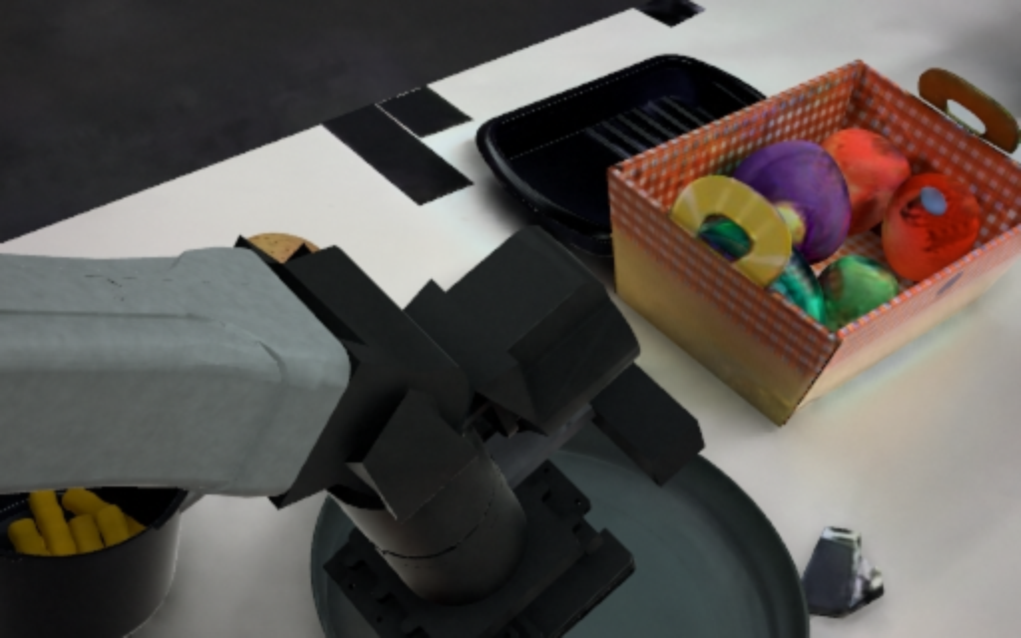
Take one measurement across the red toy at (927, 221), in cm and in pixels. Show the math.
Physical size ≈ 6.9 cm
Edges: (883, 248), (974, 195)
Apparent size = √((974 − 883)² + (248 − 195)²) = 105 px
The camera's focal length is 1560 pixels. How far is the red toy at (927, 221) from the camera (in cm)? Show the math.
Distance = focal length × physical size ÷ apparent size = 1560 × 6.9 ÷ 105 = 102.5 cm
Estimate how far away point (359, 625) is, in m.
0.759
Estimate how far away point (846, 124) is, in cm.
109.9
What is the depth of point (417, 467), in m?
0.503
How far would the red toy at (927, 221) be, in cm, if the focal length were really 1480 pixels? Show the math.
Distance = focal length × physical size ÷ apparent size = 1480 × 6.9 ÷ 105 = 97.3 cm
